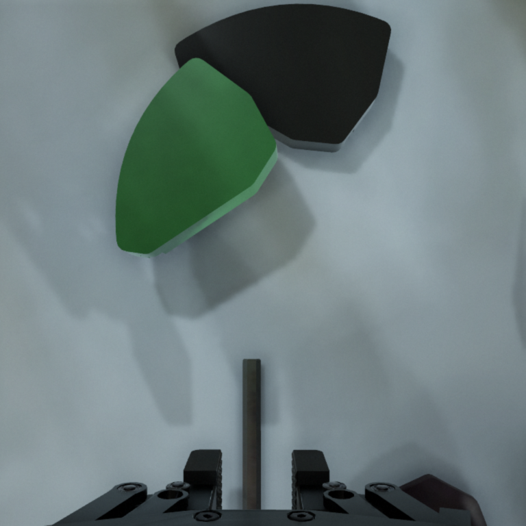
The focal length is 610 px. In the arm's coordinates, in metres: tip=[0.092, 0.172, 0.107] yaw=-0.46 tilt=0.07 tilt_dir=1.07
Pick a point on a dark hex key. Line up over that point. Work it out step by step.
Dark hex key: at (251, 494)
Where the gripper would land: (257, 472)
Offset right in the image ≈ -0.002 m
Offset up in the image ≈ -0.005 m
Image right, in the arm's axes = (cos(yaw), sin(yaw)) = (cos(-0.46), sin(-0.46)) = (0.896, -0.444)
Image up, in the arm's axes = (-sin(yaw), cos(yaw)) = (0.444, 0.896)
Move = offset right · image right + offset up · image up = -0.002 · (0.896, -0.444) + (-0.005) · (0.444, 0.896) = (-0.004, -0.004) m
Goal = tip + move = (0.092, 0.172) + (-0.004, -0.004) = (0.088, 0.168) m
Length of the move = √((-0.004)² + (-0.004)²) = 0.006 m
Lined up before moving (within 0.02 m)? 0.006 < 0.02, so yes
